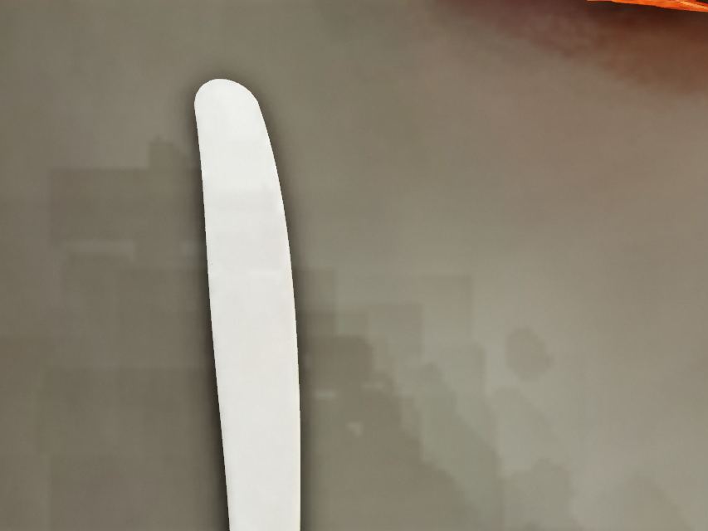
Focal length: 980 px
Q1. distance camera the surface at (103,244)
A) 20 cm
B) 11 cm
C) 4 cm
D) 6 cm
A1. A

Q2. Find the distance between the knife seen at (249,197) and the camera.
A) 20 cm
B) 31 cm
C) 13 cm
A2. A

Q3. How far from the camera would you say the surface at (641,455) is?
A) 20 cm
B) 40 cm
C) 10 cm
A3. A

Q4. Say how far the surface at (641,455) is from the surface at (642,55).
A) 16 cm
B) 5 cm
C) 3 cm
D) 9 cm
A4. D

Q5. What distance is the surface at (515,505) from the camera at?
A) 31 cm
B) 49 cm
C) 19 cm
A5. C

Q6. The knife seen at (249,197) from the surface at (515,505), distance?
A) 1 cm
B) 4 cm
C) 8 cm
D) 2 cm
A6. C

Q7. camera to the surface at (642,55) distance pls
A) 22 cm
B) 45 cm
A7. A

